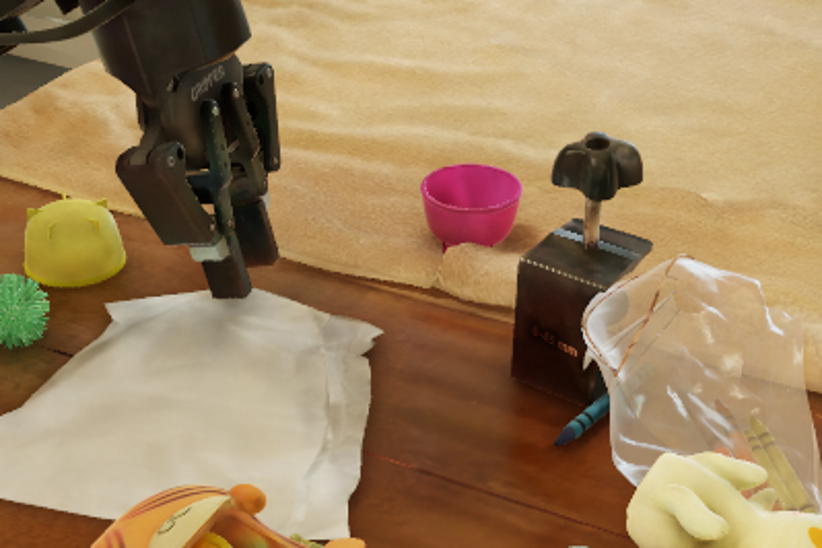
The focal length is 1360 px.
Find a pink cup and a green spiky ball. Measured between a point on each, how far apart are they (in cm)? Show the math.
Pink cup: pixel (456, 190), depth ~ 82.3 cm
Green spiky ball: pixel (3, 312), depth ~ 71.0 cm
Gap in the image plane ~ 25.8 cm
Depth gap = 82.3 - 71.0 = 11.3 cm
Straight-line distance = sqrt(gap in the image plane**2 + depth gap**2) = sqrt(25.8**2 + 11.3**2) = 28.2 cm
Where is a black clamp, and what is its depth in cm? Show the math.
Location: (575, 268)
Opposite edges: (543, 389), (622, 140)
Apparent size = sqrt((622 - 543)**2 + (389 - 140)**2) = 261 px
Physical size ~ 13.1 cm
Distance from the camera = focal length * physical size / apparent size = 1360 * 13.1 / 261 = 68.3 cm
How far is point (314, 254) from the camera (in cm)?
79.7
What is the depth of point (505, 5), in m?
1.16
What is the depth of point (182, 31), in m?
0.64
